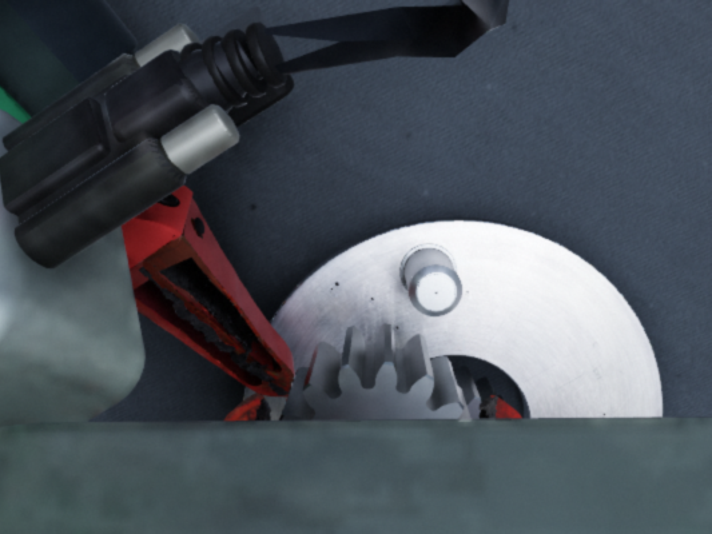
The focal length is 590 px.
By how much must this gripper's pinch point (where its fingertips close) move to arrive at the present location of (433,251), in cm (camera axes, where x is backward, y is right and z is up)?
(-4.5, 1.9, 3.8)

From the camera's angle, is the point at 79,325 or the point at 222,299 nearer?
the point at 79,325

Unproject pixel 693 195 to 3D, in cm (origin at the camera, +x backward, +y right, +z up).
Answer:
(-18.2, 10.6, 2.2)

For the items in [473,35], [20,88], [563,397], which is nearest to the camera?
[473,35]

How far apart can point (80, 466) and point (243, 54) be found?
0.187ft

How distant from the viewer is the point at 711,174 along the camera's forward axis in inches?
7.11

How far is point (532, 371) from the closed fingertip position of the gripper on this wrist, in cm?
7.8

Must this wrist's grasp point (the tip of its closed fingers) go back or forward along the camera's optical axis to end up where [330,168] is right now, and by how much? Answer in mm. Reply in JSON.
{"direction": "forward", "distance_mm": 55}

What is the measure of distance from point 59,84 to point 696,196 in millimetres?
177

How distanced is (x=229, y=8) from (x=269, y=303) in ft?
0.296

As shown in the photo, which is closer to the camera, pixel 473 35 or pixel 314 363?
pixel 473 35

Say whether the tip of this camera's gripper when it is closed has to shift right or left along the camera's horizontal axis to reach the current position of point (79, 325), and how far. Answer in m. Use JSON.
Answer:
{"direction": "left", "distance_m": 0.037}

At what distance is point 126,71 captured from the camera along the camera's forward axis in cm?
7.5

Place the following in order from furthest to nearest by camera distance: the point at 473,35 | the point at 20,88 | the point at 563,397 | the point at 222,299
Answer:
1. the point at 563,397
2. the point at 222,299
3. the point at 20,88
4. the point at 473,35

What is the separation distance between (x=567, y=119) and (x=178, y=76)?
0.462 ft

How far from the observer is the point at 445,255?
179mm

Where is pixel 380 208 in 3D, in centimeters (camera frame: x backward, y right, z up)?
(-18.7, 0.8, 1.8)

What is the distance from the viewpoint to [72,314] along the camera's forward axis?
2.79 inches

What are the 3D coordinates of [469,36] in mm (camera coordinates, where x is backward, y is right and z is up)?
(-61, 12, 24)

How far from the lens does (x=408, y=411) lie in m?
0.119

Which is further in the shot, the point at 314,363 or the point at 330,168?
the point at 330,168

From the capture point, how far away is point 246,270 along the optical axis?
0.632 ft

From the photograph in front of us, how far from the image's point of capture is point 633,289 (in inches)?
7.45

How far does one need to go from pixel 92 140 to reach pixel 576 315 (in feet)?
0.505

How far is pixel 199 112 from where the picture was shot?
0.067 meters

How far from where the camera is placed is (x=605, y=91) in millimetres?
177

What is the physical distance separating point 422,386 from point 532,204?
9.1cm
